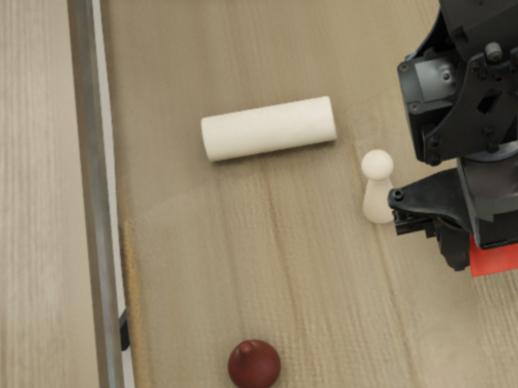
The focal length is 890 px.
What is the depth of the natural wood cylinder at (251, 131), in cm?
60.7
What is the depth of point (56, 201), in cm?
46.4
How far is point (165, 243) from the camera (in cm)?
60.4
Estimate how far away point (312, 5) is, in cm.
70.2
